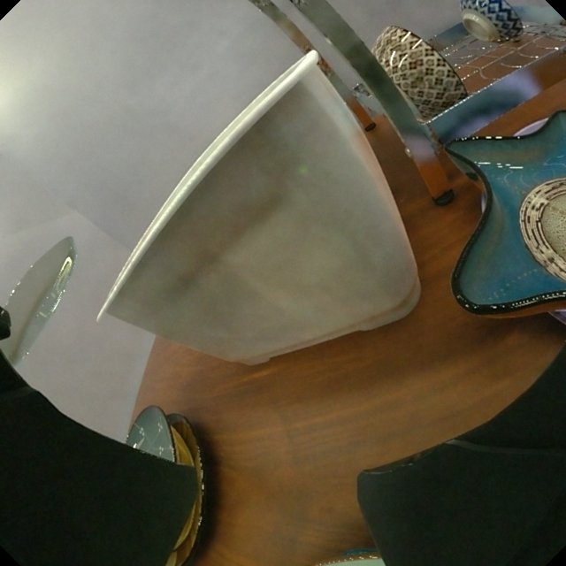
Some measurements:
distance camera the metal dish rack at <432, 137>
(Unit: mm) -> Estimated at 165 millimetres.
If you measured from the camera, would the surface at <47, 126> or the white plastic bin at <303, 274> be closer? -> It's the white plastic bin at <303, 274>.
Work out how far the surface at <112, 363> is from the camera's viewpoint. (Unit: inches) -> It's 21.9 inches away.
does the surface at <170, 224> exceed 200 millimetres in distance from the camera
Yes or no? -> no
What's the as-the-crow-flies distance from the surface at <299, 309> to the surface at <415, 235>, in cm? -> Roughly 13.1 centimetres in a straight line.
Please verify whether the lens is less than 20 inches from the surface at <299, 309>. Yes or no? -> yes
